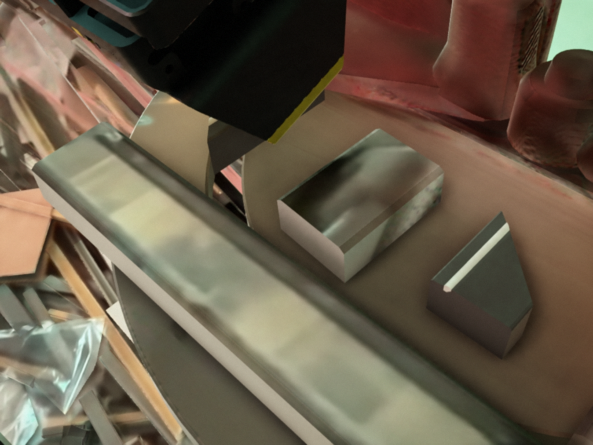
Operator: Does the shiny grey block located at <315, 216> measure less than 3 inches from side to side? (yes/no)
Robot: yes
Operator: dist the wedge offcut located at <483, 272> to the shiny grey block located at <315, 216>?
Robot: about 2.2 inches
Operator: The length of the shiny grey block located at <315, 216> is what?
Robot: about 2.1 inches
